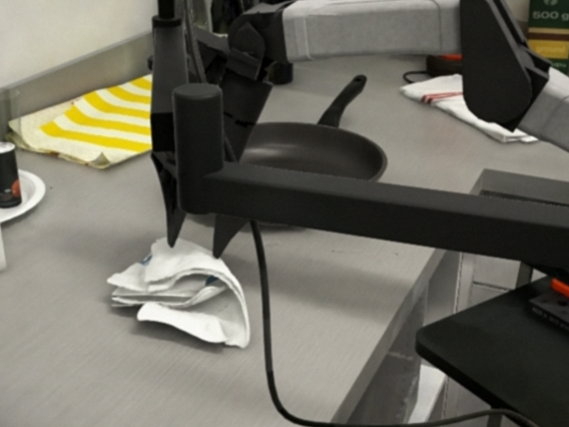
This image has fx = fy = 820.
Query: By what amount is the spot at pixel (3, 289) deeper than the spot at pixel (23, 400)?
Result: 7.5 in
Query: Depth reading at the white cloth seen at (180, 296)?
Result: 36.2 in
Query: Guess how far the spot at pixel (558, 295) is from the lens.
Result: 35.7 in
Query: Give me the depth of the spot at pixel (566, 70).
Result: 71.6 in
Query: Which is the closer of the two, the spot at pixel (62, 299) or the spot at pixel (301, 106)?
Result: the spot at pixel (62, 299)
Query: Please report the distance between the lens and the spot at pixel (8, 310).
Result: 37.7 in
